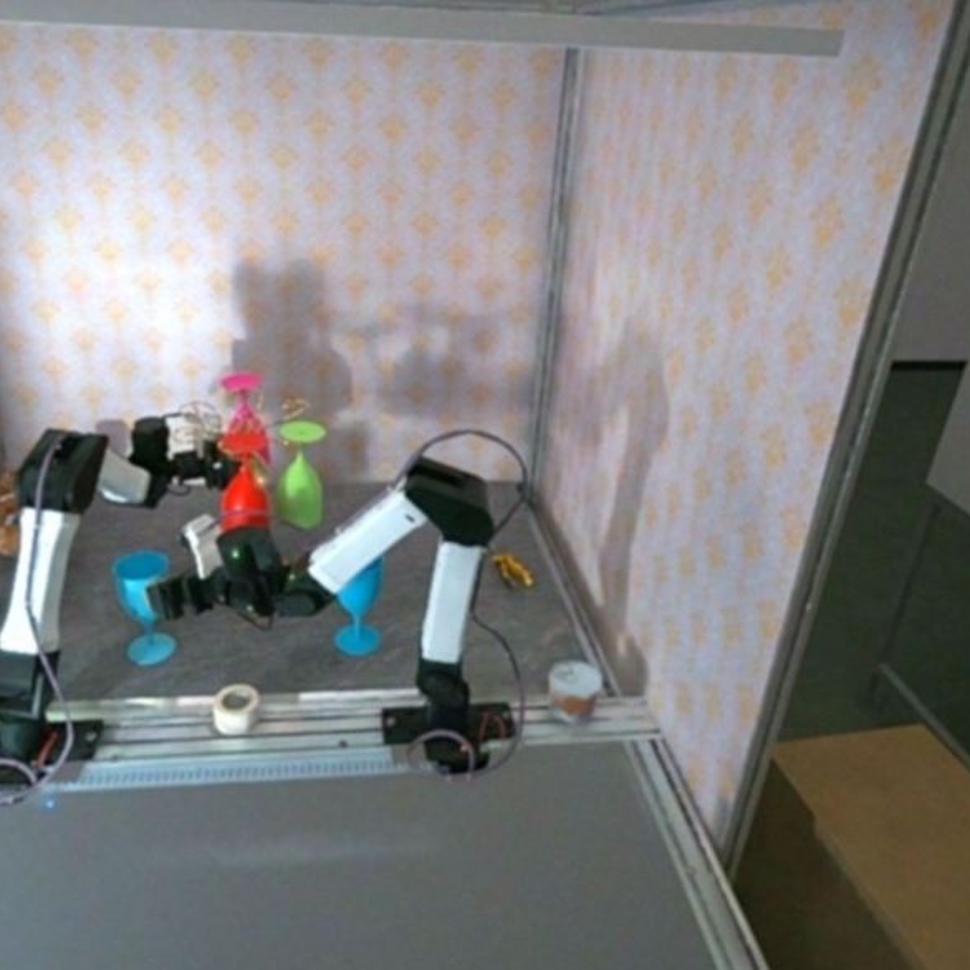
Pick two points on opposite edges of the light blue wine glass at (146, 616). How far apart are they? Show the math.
Real span ≈ 18.4 cm
Endpoints: (138, 553), (152, 663)
Apparent span = √((152 − 138)² + (663 − 553)²) = 111 px
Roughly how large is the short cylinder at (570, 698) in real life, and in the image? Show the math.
Real span ≈ 9.5 cm
Endpoints: (564, 723), (579, 662)
Apparent span = √((579 − 564)² + (723 − 662)²) = 63 px
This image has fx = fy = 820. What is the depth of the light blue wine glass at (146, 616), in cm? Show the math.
Distance = focal length × real span ÷ apparent span = 820 × 18.4 ÷ 111 = 135.9 cm
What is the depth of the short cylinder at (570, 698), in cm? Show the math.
Distance = focal length × real span ÷ apparent span = 820 × 9.5 ÷ 63 = 123.7 cm
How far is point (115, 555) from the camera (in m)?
1.612
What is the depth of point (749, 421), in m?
0.970
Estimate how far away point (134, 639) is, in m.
1.387
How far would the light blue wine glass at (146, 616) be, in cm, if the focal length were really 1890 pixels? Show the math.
Distance = focal length × real span ÷ apparent span = 1890 × 18.4 ÷ 111 = 313.3 cm
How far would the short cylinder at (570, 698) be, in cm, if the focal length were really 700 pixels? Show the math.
Distance = focal length × real span ÷ apparent span = 700 × 9.5 ÷ 63 = 105.6 cm
